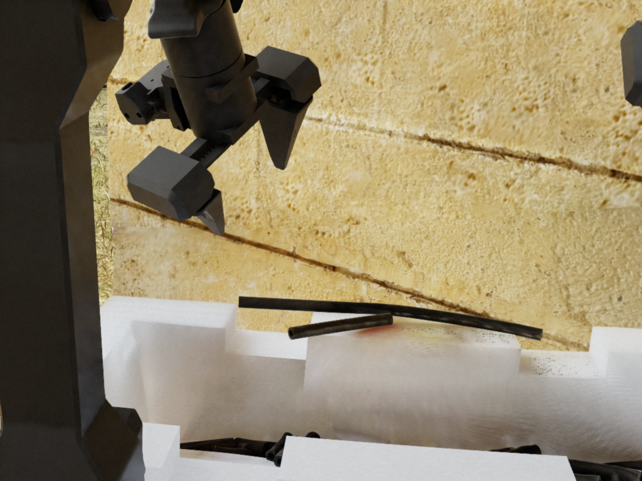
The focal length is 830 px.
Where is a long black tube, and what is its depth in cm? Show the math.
Position in the image: (520, 328)
Endpoints: (238, 297), (542, 330)
Span in the image = √((542 − 238)² + (330 − 297)²) = 306 px
Actual span ≈ 29.6 cm
Depth = focal length × actual span ÷ span in the image = 830 × 29.6 ÷ 306 = 80.3 cm
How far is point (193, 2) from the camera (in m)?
0.563
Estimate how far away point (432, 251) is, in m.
1.061
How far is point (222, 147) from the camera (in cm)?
65.8
